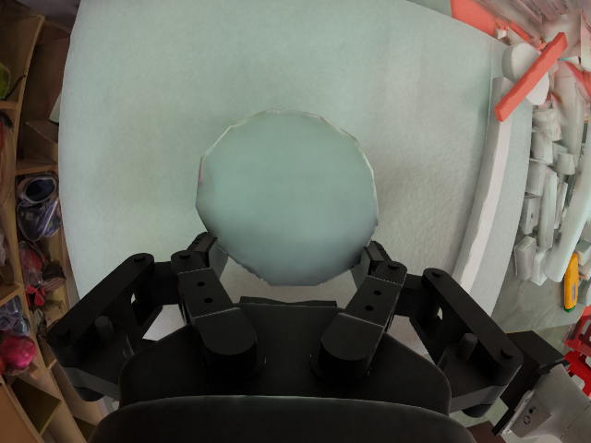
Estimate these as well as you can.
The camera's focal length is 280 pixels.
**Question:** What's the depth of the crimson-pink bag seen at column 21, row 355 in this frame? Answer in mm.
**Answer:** 586 millimeters

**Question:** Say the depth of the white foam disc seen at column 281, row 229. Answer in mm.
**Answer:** 127 millimeters

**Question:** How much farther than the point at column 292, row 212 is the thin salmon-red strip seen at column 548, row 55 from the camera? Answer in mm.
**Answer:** 63 millimeters

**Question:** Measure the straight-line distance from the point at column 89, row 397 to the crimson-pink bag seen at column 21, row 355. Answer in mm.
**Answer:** 1153 millimeters

